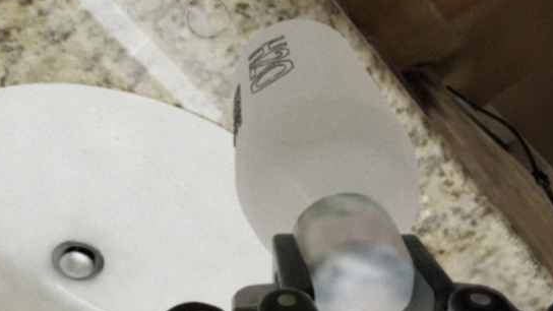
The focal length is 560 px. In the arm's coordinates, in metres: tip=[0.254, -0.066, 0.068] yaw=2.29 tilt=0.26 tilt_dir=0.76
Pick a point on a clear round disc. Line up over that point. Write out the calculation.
Clear round disc: pixel (207, 15)
Going straight down, the gripper lands at: (301, 101)
Error right in the picture ≈ -0.049 m
Error up in the picture ≈ 0.020 m
Picture right, in the arm's axes = (cos(yaw), sin(yaw)) = (cos(2.29), sin(2.29)) = (-0.659, 0.752)
Picture up, in the arm's axes = (-sin(yaw), cos(yaw)) = (-0.752, -0.659)
Move = error right · picture right + error up · picture up = -0.049 · (-0.659, 0.752) + 0.020 · (-0.752, -0.659) = (0.017, -0.050) m
Goal = tip + move = (0.254, -0.066) + (0.017, -0.050) = (0.271, -0.116) m
Distance to move = √(0.017² + (-0.050)²) = 0.053 m
Lined up already (within 0.02 m)? 0.053 ≥ 0.02, so no
